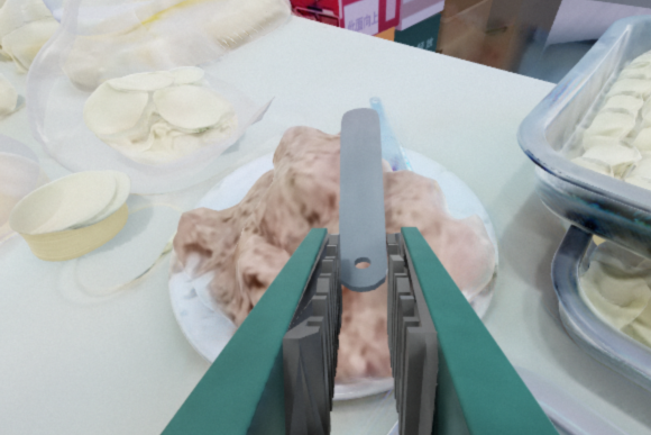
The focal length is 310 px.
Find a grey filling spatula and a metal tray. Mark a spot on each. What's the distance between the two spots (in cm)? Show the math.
Grey filling spatula: at (360, 166), depth ~ 13.4 cm
Metal tray: at (633, 361), depth ~ 13.7 cm
Offset across the image ~ 14.9 cm
Depth offset = 13.7 - 13.4 = 0.3 cm
Straight-line distance = sqrt(offset across the image**2 + depth offset**2) = sqrt(14.9**2 + 0.3**2) = 14.9 cm
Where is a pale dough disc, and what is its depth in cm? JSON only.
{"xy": [73, 200], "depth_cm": 23.5}
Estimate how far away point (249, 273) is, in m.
0.16
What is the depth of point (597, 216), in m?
0.16
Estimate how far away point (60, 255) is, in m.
0.23
